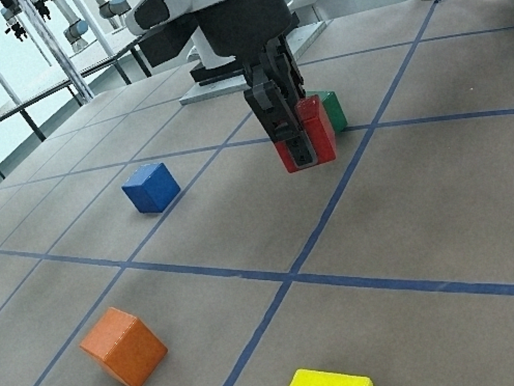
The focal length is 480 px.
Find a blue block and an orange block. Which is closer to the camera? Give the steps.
Blue block: pixel (142, 190), depth ~ 61.8 cm
Orange block: pixel (118, 358), depth ~ 38.7 cm
Comparison: 38.7 < 61.8
Closer to the camera: orange block
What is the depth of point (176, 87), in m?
1.11
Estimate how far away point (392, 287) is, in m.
0.36
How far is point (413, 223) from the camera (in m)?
0.40
